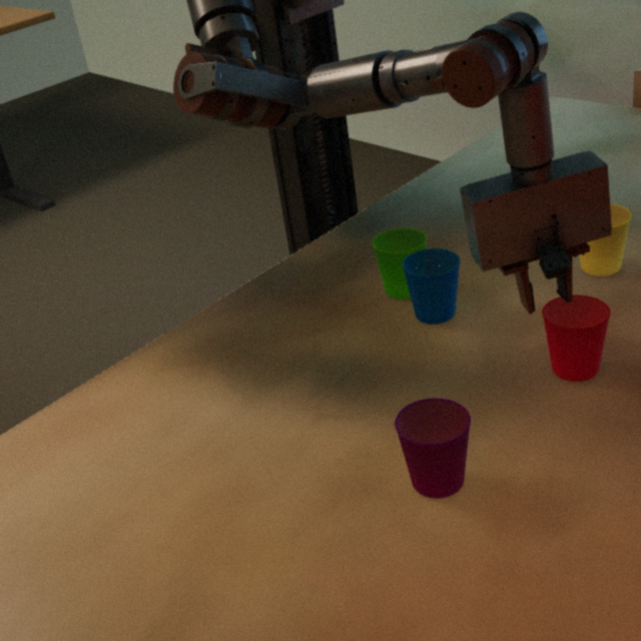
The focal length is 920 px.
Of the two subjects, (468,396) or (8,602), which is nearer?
(8,602)

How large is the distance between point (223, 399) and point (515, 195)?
0.438 metres

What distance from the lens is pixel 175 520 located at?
3.152 feet

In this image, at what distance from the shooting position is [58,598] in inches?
34.98

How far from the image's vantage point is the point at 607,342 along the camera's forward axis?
1130 millimetres

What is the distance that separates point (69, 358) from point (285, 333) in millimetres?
1608

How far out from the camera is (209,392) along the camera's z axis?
1154mm

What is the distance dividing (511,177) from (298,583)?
18.16 inches

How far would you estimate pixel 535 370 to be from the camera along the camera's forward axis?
1.101 meters

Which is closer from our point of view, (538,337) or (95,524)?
(95,524)

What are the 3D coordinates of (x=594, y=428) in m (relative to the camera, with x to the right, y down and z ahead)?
(0.297, 0.117, 0.996)

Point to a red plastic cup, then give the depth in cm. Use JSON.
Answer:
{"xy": [581, 323], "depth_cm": 108.9}

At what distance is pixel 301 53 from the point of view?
5.837 ft

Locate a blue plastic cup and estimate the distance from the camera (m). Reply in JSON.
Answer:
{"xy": [425, 287], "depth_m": 1.178}

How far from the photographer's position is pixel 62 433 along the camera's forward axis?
1121mm

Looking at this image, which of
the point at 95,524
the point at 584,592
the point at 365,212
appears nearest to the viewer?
the point at 584,592

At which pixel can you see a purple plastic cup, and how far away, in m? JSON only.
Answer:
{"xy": [433, 445], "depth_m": 0.882}

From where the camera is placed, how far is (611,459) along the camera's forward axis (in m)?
0.950

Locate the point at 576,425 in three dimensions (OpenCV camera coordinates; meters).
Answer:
(0.279, 0.114, 1.004)

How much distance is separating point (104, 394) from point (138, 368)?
64 millimetres
